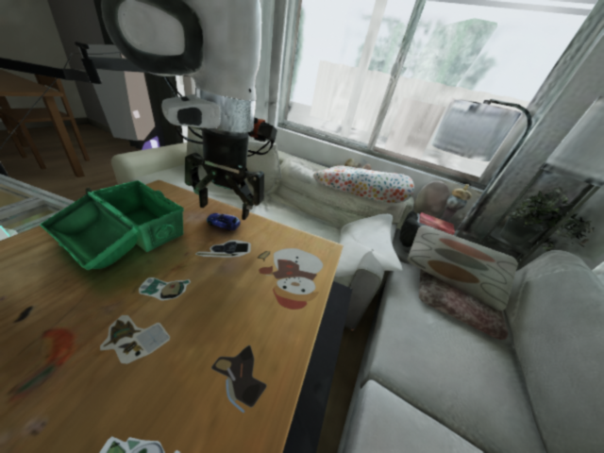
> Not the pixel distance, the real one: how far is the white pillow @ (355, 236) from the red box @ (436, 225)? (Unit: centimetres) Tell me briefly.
Around 63.7 centimeters.
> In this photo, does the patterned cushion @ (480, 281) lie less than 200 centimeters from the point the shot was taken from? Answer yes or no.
yes
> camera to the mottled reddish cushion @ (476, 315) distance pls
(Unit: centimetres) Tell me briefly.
About 99.8 centimeters.
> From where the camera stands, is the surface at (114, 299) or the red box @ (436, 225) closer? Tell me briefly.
The surface at (114, 299), by the look of it.
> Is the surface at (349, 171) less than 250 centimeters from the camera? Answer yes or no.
yes
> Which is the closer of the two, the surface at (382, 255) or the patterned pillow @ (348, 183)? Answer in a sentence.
The surface at (382, 255) is nearer.
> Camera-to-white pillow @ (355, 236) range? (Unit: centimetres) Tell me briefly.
Estimated at 137.3 centimeters.
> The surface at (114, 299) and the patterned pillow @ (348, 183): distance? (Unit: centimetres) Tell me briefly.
144.3 centimeters or so.
